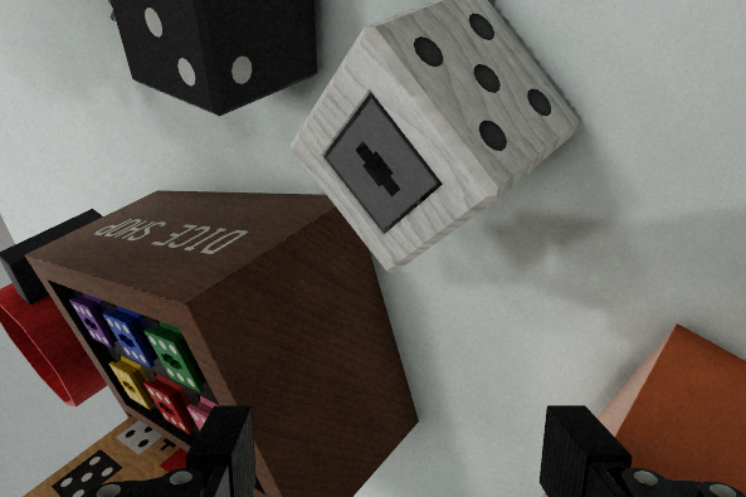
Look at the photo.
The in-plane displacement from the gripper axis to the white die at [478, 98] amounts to 0.8 in to the right and 2.8 in up.
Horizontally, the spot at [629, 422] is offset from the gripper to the right.
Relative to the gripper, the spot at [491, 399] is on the right.
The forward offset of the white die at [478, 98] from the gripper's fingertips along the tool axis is 1.3 in.
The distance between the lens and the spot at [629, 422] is 5.2 in.
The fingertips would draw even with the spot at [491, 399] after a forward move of 4.5 in.
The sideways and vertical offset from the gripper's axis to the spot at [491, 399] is 2.0 in to the right and 1.7 in down.
